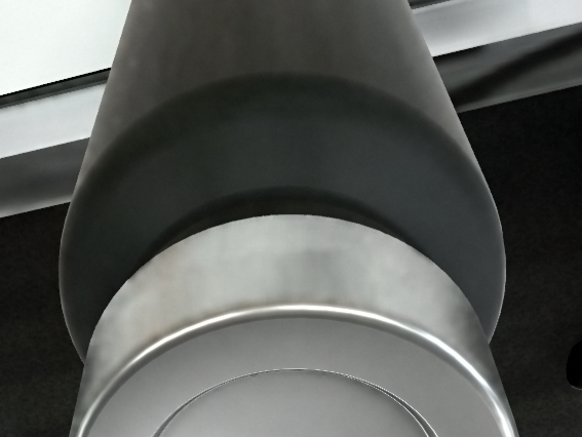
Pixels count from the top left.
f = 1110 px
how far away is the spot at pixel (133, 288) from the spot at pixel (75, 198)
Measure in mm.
approx. 36 mm
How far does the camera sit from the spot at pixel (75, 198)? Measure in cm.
approx. 17.1 cm
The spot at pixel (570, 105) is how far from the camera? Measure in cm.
approx. 121.6 cm
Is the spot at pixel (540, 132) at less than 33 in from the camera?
no
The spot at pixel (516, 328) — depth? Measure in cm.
approx. 134.9 cm
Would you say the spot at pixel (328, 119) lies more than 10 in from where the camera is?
no
